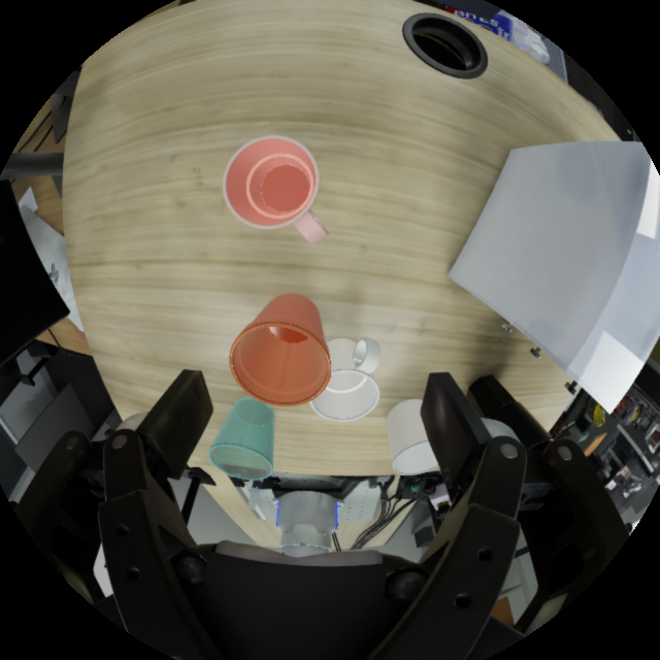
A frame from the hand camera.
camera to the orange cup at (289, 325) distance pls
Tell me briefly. The depth is 15.9 cm.
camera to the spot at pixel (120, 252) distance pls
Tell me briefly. The depth is 20.5 cm.
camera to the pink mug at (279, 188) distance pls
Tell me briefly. The depth is 18.8 cm.
